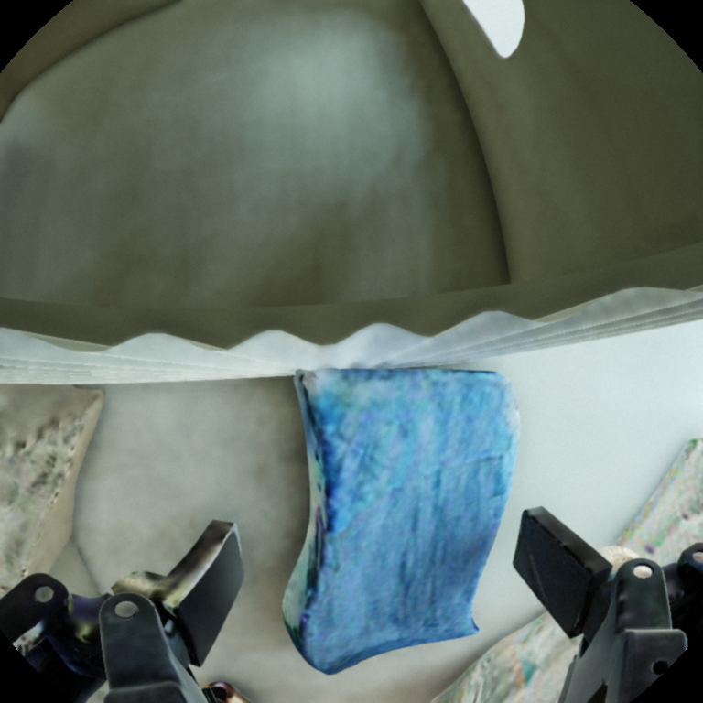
Operator: Give me the depth of the blue kitchen sponge near (397,529).
Robot: ~76 millimeters
Operator: What is the direct line distance between the spot at pixel (347,589) and the blue kitchen sponge near (397,529)?
Robot: ~23 millimeters
Operator: So how far away from us is the spot at pixel (582,403) in this picture?
Robot: ~98 millimeters
Operator: Which has the larger distance to the camera, the spot at pixel (347,589) or the spot at pixel (437,254)?
Robot: the spot at pixel (437,254)
Operator: From the spot at pixel (582,403), how far is the spot at pixel (365,282)?
Robot: ~97 millimeters
Operator: Kindly provide the distance between the spot at pixel (462,384) and the spot at pixel (336,690).
Robot: ~172 millimeters
